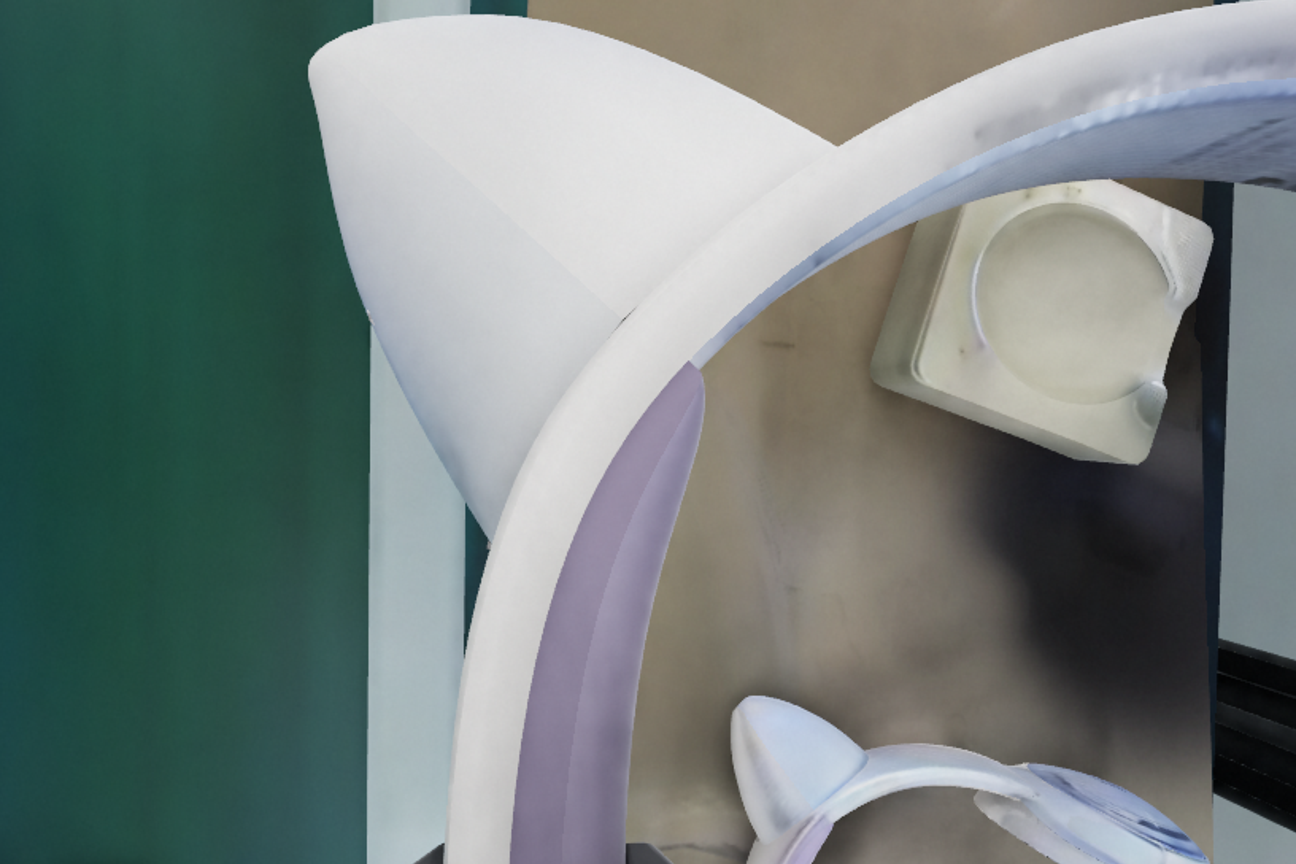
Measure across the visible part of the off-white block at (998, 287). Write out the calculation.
Physical span ~ 11.8 cm
Edges: (905, 257), (1172, 345)
Apparent span = sqrt((1172 - 905)**2 + (345 - 257)**2) = 281 px
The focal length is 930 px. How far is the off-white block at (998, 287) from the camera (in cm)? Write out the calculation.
Depth = focal length * physical span / apparent span = 930 * 11.8 / 281 = 39.1 cm
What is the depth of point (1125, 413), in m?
0.38
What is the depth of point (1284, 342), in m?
1.27
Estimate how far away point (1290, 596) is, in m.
1.28
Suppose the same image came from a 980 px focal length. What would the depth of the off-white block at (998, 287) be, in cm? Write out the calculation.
Depth = focal length * physical span / apparent span = 980 * 11.8 / 281 = 41.2 cm
